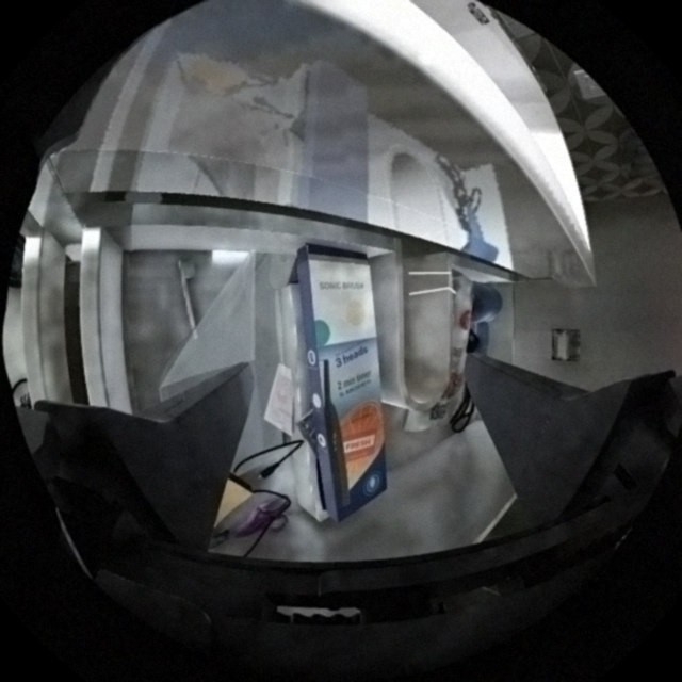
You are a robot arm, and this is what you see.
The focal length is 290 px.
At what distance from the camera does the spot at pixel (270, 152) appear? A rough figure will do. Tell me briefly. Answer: Estimated at 9 cm.
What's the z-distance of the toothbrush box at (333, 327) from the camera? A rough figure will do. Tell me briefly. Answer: Roughly 28 cm.
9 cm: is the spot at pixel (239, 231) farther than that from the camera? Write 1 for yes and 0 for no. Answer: 1
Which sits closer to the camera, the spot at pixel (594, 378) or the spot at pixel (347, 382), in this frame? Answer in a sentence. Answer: The spot at pixel (347, 382) is in front.
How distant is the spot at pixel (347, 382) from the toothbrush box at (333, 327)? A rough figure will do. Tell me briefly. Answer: Looks like 6 cm.
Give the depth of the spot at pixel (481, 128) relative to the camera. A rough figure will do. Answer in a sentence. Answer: The depth is 7 cm.
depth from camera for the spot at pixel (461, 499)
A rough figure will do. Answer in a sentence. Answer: It's about 34 cm away.
